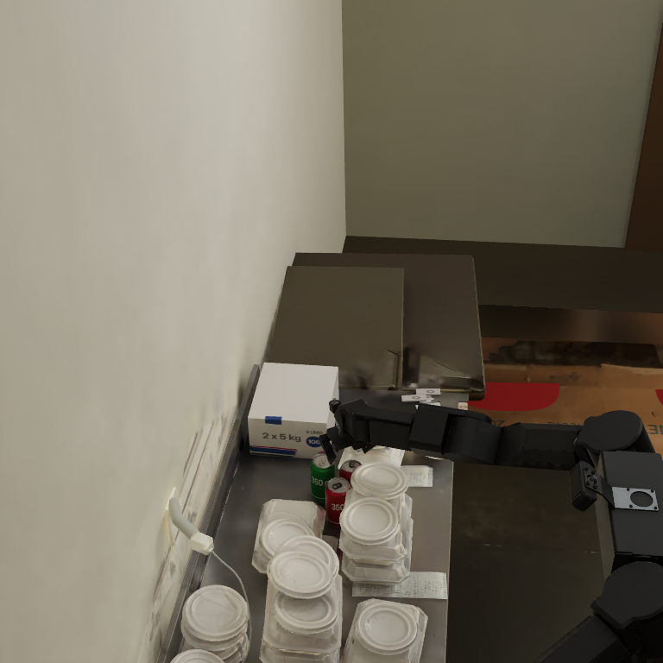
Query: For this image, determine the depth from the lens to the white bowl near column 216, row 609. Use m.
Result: 2.08
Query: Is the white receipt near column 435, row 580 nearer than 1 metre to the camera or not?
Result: no
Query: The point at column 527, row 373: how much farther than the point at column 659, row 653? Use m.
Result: 2.68
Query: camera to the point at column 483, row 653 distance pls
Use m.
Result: 3.14
